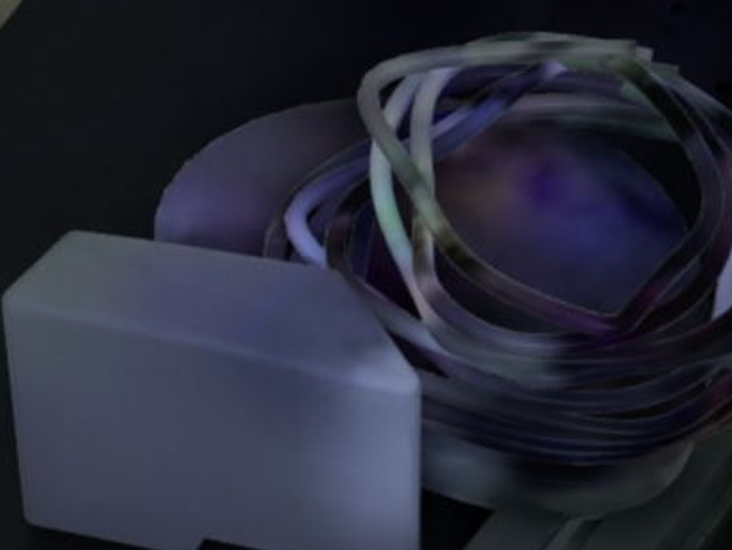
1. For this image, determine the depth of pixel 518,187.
Approx. 100.6 centimetres.
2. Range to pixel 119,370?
Approx. 94.5 centimetres.
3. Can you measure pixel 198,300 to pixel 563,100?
Approx. 13.0 centimetres.
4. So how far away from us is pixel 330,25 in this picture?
Approx. 113.3 centimetres.
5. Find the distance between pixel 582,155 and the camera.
Approx. 101.5 centimetres.
